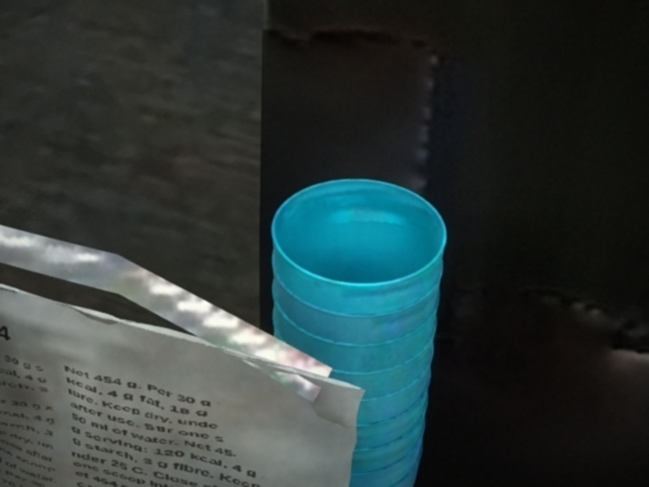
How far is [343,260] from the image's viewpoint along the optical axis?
21.11 inches

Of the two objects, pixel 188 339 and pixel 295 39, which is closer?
pixel 188 339

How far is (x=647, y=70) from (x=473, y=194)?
6.62 inches

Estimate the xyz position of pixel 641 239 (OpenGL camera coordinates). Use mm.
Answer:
(240, 3, -822)

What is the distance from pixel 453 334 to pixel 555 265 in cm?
12.1

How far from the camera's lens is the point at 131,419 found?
44.1 cm

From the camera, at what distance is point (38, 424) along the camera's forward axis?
0.464 metres

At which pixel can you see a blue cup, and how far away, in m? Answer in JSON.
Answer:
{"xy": [352, 243], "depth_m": 0.531}

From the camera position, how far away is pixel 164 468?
1.481ft

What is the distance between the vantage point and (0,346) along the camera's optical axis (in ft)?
1.453

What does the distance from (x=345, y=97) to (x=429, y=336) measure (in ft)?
1.207

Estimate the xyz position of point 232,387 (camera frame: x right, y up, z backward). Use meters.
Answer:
(-0.035, -0.055, -0.416)

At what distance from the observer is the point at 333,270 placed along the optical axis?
1.764ft

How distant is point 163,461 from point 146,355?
55mm

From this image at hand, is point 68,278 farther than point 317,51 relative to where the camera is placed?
No

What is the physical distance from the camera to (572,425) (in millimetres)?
954

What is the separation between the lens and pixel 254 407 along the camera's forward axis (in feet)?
1.383

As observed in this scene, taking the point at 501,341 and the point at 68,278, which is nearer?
the point at 68,278
